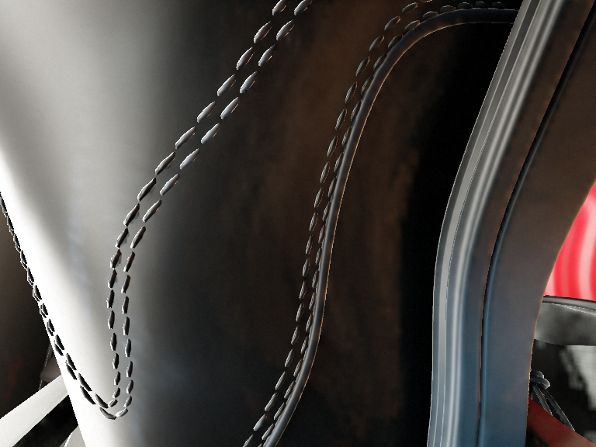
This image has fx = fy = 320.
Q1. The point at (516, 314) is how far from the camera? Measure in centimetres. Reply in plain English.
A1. 4.9 cm from the camera.

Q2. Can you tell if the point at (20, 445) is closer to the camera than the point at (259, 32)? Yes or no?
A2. No.

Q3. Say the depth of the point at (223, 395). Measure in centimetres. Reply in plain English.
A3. The camera is 4.0 cm from the point at (223, 395).

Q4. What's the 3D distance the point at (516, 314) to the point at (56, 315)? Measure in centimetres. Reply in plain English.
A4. Roughly 6.5 cm.

